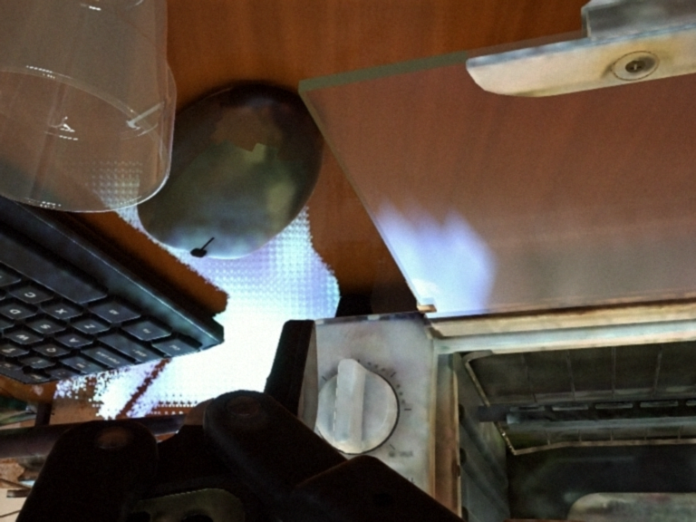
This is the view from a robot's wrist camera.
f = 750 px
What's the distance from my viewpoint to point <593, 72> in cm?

16.8 centimeters.

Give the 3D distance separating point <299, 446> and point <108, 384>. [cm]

44.1 centimeters.

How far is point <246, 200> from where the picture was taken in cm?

24.1 centimeters.

